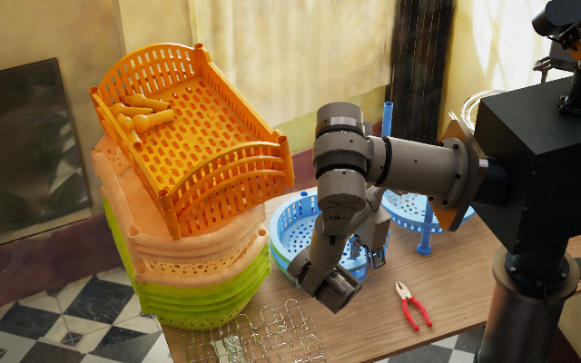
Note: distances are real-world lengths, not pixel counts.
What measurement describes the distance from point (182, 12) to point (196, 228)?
0.920 meters

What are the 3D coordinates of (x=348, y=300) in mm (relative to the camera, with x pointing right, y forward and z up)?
(109, 1582, -225)

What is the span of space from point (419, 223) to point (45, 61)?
1183 millimetres

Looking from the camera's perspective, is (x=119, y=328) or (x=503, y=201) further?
(x=119, y=328)

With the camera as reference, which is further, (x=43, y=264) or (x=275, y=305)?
(x=43, y=264)

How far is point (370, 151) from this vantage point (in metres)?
1.289

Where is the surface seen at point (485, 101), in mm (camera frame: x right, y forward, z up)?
(316, 1363, 130)

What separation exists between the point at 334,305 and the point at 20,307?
5.782ft

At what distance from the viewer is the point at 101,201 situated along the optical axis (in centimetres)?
285.6

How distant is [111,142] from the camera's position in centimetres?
201.5

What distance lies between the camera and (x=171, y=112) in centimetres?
192.6

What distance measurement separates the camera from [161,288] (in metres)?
1.821

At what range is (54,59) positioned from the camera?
8.035 ft

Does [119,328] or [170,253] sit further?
[119,328]

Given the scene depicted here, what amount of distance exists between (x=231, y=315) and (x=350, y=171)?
32.00 inches

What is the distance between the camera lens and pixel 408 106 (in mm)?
3111

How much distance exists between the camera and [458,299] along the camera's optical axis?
202.8cm
